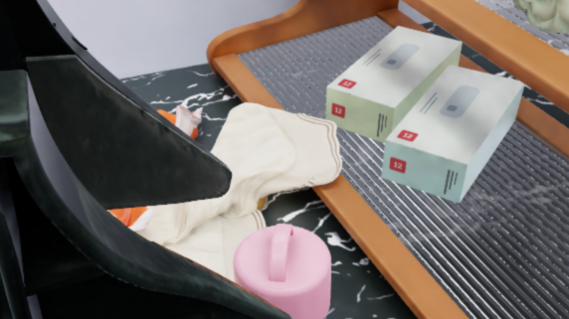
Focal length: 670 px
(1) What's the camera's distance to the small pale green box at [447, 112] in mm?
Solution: 455 mm or so.
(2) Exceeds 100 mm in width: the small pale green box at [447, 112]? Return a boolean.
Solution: false
